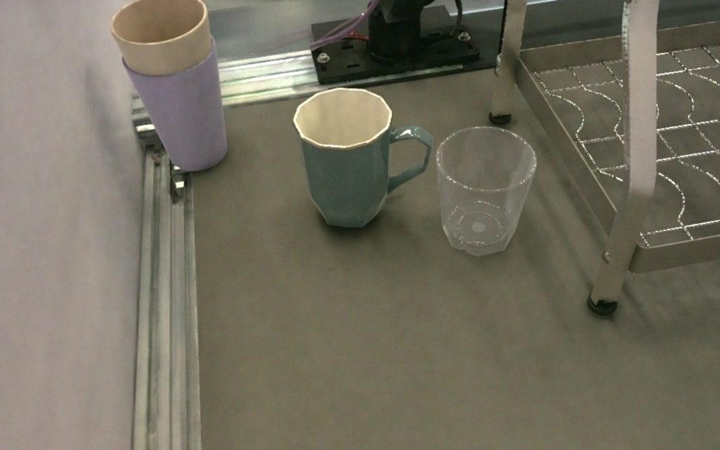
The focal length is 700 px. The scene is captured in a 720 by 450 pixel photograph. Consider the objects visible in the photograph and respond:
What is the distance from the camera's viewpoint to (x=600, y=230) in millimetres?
647

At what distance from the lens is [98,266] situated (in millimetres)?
575

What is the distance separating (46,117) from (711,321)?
0.55 metres

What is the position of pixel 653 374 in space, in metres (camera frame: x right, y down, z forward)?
(0.228, 0.116, 0.542)

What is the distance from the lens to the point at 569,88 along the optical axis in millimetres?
716

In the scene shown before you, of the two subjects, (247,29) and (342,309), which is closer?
(342,309)

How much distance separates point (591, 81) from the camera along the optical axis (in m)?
0.80

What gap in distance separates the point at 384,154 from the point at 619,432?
0.942 ft

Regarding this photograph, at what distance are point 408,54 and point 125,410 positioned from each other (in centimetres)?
49.9

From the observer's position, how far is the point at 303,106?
61.6cm

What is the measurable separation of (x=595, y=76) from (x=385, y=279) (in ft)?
1.26

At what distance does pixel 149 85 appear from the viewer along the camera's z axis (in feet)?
2.09

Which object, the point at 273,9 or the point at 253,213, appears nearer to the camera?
the point at 253,213

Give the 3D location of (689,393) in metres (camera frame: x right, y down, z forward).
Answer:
(0.250, 0.128, 0.529)

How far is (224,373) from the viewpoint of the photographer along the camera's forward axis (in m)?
0.56

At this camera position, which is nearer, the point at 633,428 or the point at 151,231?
the point at 633,428

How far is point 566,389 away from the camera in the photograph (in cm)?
53.6
